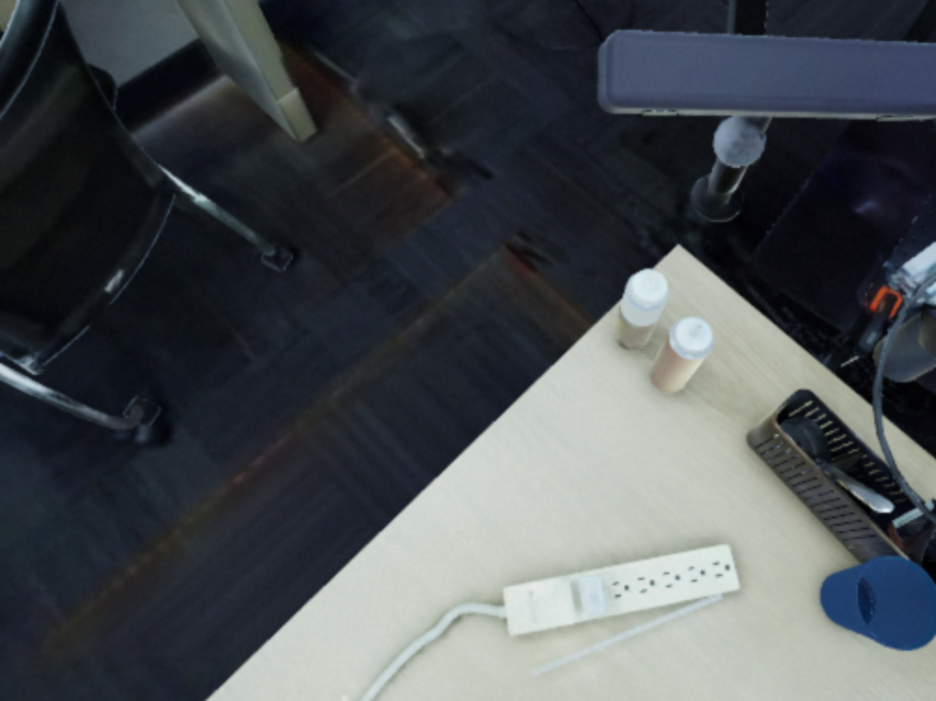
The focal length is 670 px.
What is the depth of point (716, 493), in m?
0.800
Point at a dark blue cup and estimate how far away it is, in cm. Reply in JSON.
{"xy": [869, 604], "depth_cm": 75.1}
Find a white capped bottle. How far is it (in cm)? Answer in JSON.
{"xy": [625, 329], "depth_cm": 80.3}
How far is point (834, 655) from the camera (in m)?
0.740
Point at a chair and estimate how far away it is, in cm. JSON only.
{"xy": [81, 189], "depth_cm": 100.8}
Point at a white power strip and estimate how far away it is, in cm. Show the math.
Position in the image: (560, 593)
Endpoints: (499, 613), (734, 566)
Span in pixels = sqrt((734 - 499)^2 + (613 - 566)^2) = 240 px
True span ≈ 26.2 cm
Distance = focal length * true span / span in pixels = 670 * 26.2 / 240 = 73.1 cm
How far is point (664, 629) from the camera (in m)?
0.742
